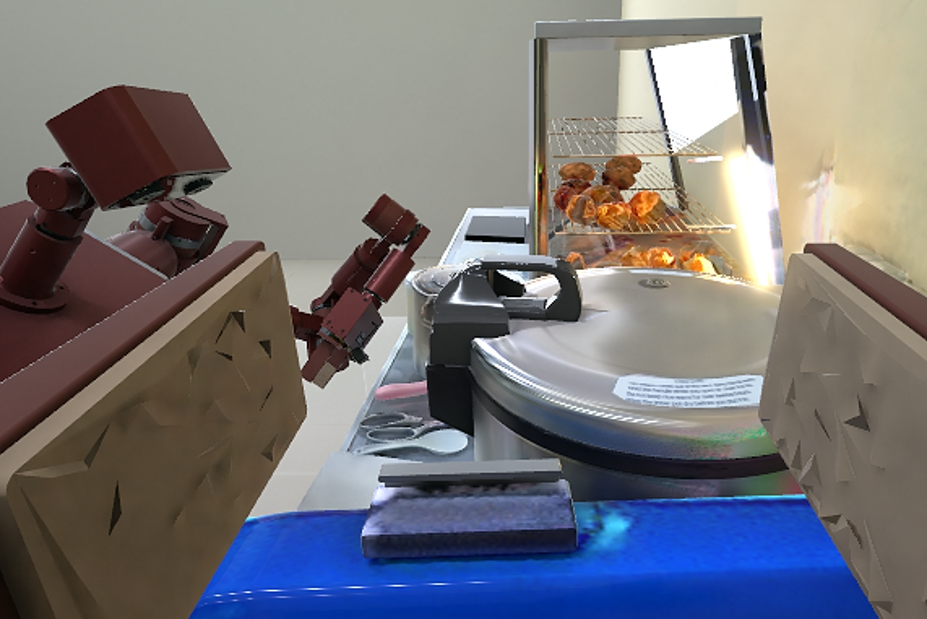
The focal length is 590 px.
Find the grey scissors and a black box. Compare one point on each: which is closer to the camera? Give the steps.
Grey scissors: pixel (396, 428), depth: about 98.6 cm
Black box: pixel (508, 236), depth: about 204.8 cm
Depths: 98.6 < 204.8
Closer to the camera: grey scissors
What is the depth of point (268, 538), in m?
0.111
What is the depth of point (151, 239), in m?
0.811
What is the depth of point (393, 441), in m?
0.953
